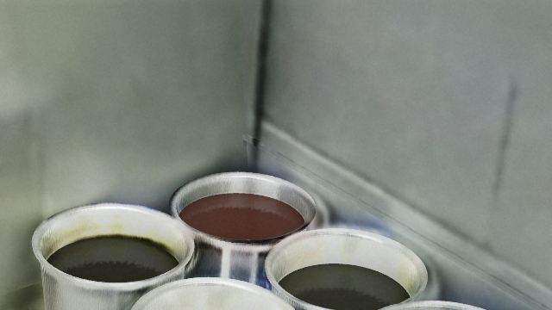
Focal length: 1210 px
Is the separation between the spot at (x=476, y=170) and the camera under 2.5 metres? Yes or no?
Yes.

Which one is deeper in the image, the spot at (x=514, y=38) or the spot at (x=276, y=46)?
spot at (x=276, y=46)

Give me the range from the camera to the spot at (x=429, y=130). [meters]
1.20

Could you estimate how far the spot at (x=197, y=83) is from the camera, in meters?
1.37

Is the spot at (x=159, y=58) at less than 3 metres from the camera? Yes or no?
Yes.

